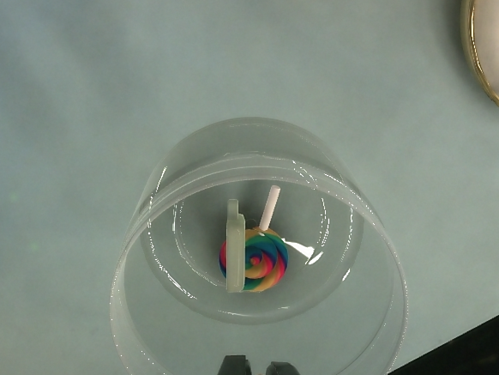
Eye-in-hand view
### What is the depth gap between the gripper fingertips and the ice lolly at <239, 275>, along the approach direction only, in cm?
Along where the gripper points, the separation between its tips and the ice lolly at <239, 275> is 6.3 centimetres.

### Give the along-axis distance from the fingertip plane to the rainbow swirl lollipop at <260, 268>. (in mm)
To be level with the rainbow swirl lollipop at <260, 268>, the gripper must still advance 75 millimetres.

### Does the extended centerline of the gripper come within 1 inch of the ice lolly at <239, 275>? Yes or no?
No.

